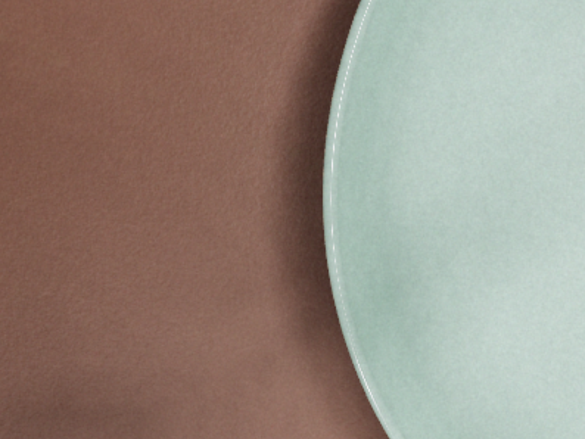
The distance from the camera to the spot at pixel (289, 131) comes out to 20.7 centimeters.
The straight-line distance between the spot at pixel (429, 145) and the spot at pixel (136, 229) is 7.2 centimeters.
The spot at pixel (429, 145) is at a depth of 19.3 centimeters.
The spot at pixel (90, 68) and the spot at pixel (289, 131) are 4.9 centimeters apart.
